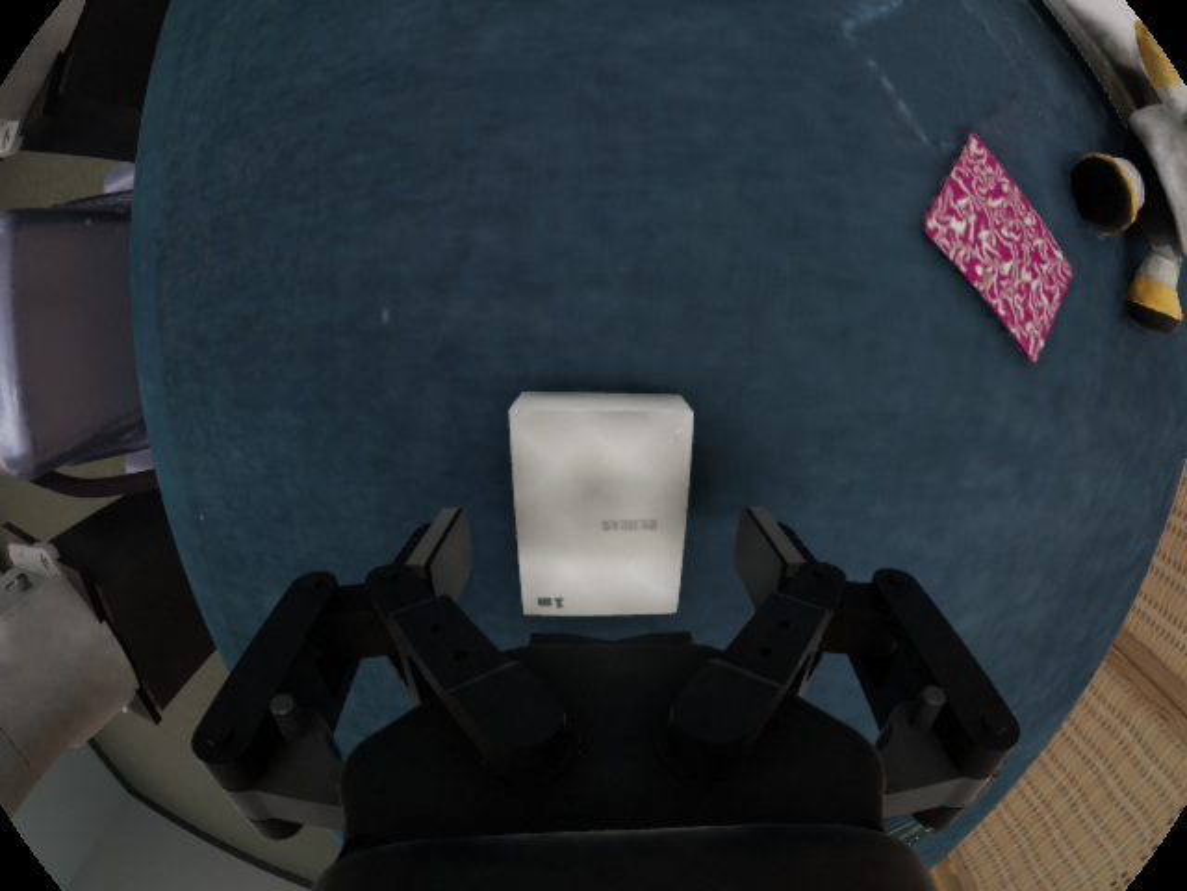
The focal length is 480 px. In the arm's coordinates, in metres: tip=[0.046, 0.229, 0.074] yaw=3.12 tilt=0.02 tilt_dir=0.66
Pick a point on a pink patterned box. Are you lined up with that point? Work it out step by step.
Pink patterned box: pixel (1002, 264)
Going straight down, the gripper lands at: (603, 498)
Gap right in the picture ≈ 0.166 m
Gap up in the picture ≈ 0.102 m
Picture right, in the arm's axes = (cos(yaw), sin(yaw)) = (cos(3.12), sin(3.12)) = (-1.000, 0.022)
Picture up, in the arm's axes = (-sin(yaw), cos(yaw)) = (-0.022, -1.000)
Move = gap right × picture right + gap up × picture up = 0.166 × (-1.000, 0.022) + 0.102 × (-0.022, -1.000) = (-0.168, -0.098) m
Goal = tip + move = (0.046, 0.229) + (-0.168, -0.098) = (-0.122, 0.131) m
Distance to move = √((-0.168)² + (-0.098)²) = 0.194 m
Lined up (within 0.02 m)? 0.194 ≥ 0.02, so no
